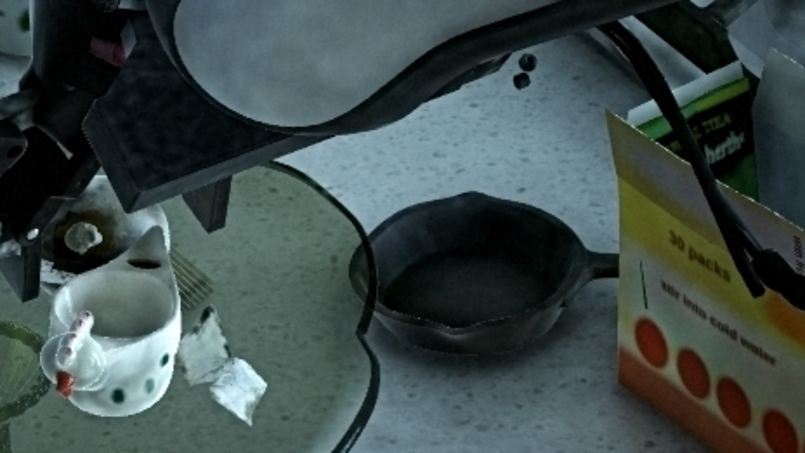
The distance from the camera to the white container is 1.6m.
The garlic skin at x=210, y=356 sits 1.6m from the camera.
